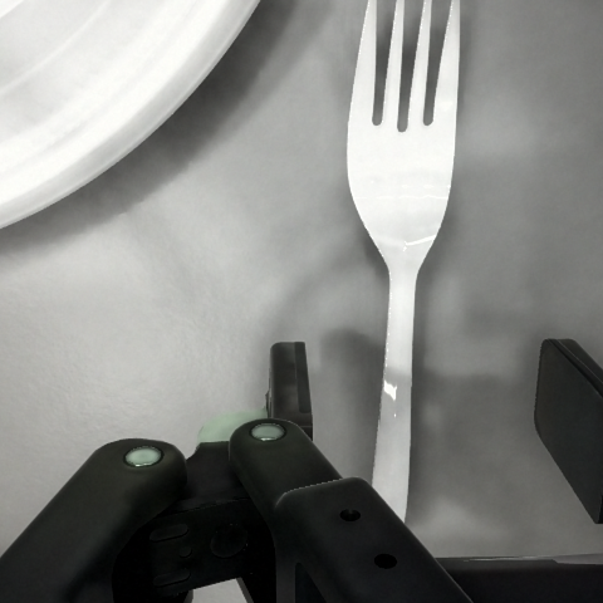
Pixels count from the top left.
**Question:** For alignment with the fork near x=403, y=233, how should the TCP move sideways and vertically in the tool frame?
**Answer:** Left by 0.1 inches, then up by 1.1 inches.

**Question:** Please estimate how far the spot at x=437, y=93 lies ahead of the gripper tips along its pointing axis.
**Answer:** 0.7 inches.

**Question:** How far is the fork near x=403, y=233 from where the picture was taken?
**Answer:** 6.9 inches.

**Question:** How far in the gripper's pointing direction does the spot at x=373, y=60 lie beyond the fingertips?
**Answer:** 0.6 inches.

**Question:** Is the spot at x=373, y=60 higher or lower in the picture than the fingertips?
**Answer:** Higher.

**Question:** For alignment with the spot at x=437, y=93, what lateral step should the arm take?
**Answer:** Right by 0.2 inches.

